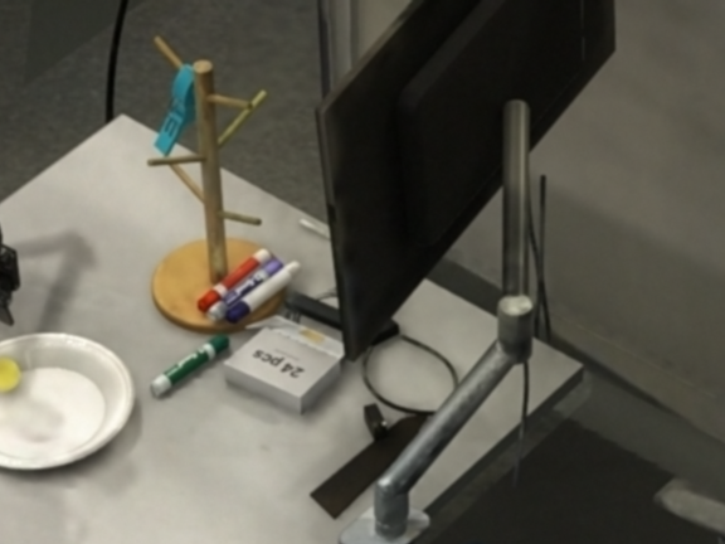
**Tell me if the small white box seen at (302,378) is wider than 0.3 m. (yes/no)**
No.

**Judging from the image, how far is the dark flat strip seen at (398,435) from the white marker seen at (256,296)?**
0.27 m.

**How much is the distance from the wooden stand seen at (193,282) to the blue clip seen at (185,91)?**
0.29 m.

